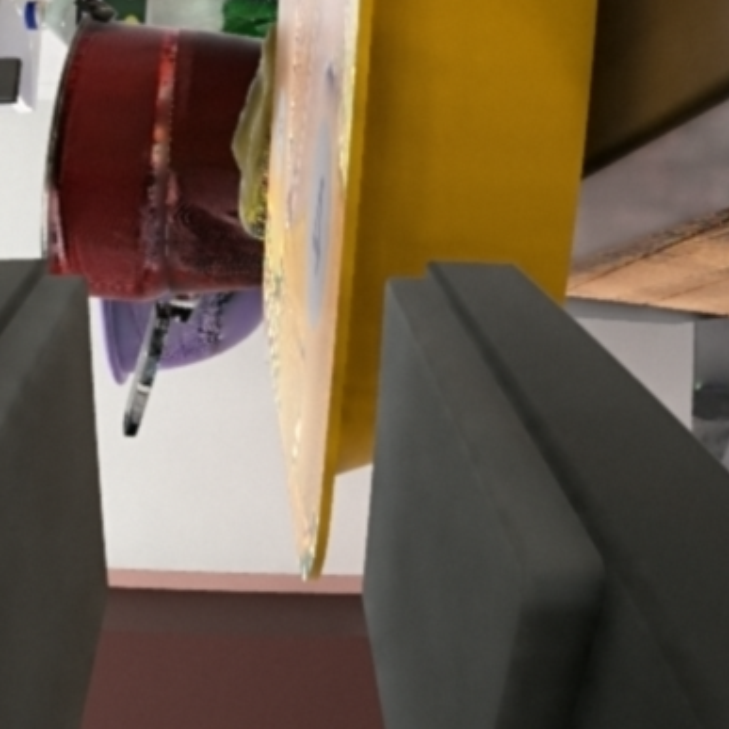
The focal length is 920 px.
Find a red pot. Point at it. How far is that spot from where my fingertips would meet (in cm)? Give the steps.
Where the fingertips would meet: pixel (236, 446), depth: about 6.8 cm
Red pot: pixel (106, 130), depth: about 50.4 cm
Ahead = object depth - fingertip depth = 50.4 - 6.8 = 43.6 cm
Right of the fingertips: about -8.0 cm
Down from the fingertips: about -16.4 cm
Straight-line distance = sqrt(ahead^2 + right^2 + down^2) = sqrt(43.6^2 + (-8.0)^2 + (-16.4)^2) = 47.3 cm
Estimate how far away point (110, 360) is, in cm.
78.9
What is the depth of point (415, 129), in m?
0.11
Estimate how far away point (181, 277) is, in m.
0.56
